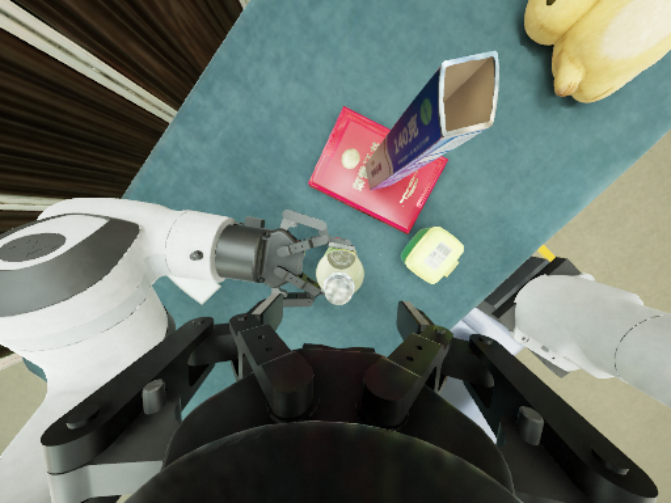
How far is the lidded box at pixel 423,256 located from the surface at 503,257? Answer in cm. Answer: ~20 centimeters
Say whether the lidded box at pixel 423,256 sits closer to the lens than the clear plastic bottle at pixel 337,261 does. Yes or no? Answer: no
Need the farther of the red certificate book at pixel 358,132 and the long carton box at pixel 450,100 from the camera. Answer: the red certificate book
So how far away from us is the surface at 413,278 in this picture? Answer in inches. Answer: ~16 inches
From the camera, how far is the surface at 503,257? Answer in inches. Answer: ~16 inches
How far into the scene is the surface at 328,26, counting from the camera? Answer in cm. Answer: ~34 centimeters
